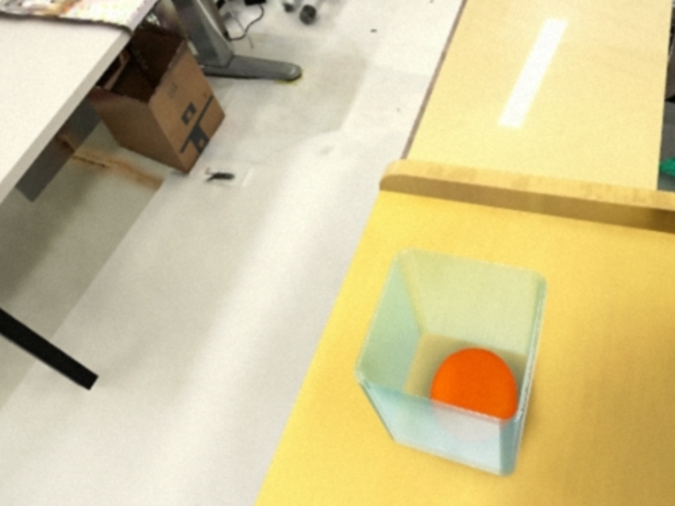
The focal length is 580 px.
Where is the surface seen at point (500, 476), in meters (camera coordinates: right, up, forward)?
(0.069, -0.095, 0.253)

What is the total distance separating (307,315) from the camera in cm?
149.3

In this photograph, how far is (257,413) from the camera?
1.380 metres

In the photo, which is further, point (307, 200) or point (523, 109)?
point (307, 200)

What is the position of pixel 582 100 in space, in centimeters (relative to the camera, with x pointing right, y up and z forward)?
(16.6, 10.4, 38.4)

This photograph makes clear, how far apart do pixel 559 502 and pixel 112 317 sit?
156.0 cm

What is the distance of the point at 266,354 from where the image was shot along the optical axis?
145.8 cm

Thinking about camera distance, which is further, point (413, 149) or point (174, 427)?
point (174, 427)

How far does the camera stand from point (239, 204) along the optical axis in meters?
1.755

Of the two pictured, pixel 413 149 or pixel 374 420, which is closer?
pixel 374 420

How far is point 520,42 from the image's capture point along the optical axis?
428mm

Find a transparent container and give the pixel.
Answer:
[401,344]

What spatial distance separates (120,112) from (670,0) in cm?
167.7

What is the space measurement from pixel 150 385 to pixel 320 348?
1298 mm

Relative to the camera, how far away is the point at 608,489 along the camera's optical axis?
241mm

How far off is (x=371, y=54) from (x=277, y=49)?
0.385 meters

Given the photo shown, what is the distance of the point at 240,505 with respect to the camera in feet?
4.188

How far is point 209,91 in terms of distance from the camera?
1.890 meters
